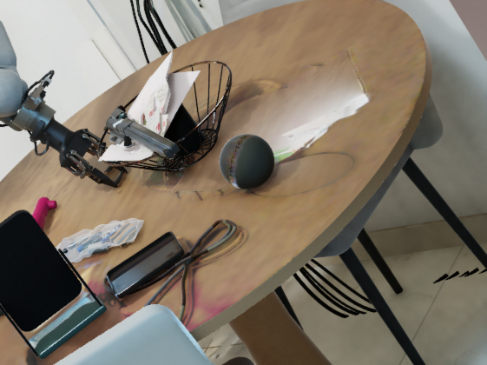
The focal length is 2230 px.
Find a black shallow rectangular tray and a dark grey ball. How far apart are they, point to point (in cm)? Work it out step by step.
Black shallow rectangular tray: pixel (145, 260), depth ≈ 408.3 cm
Dark grey ball: pixel (244, 171), depth ≈ 403.4 cm
Gap across the image ≈ 24.3 cm
Depth gap = 408.3 - 403.4 = 4.9 cm
Total distance = sqrt(gap across the image^2 + depth gap^2) = sqrt(24.3^2 + 4.9^2) = 24.8 cm
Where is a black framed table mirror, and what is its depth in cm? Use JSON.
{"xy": [41, 273], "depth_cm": 400.8}
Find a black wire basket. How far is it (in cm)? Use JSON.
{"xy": [223, 110], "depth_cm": 426.4}
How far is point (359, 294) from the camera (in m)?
5.075
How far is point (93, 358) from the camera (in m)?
3.710
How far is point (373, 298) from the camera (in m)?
4.594
